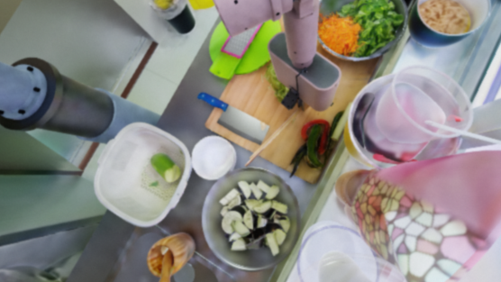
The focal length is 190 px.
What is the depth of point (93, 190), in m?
1.351
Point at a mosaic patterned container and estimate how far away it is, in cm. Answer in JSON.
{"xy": [433, 209], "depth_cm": 17.6}
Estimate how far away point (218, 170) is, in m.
0.585
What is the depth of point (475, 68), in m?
0.382
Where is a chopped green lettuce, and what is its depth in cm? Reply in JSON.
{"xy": [374, 17], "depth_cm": 51.3}
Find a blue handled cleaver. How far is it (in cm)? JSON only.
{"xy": [233, 122], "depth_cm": 58.9}
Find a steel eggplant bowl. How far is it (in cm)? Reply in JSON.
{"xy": [213, 204], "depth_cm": 54.0}
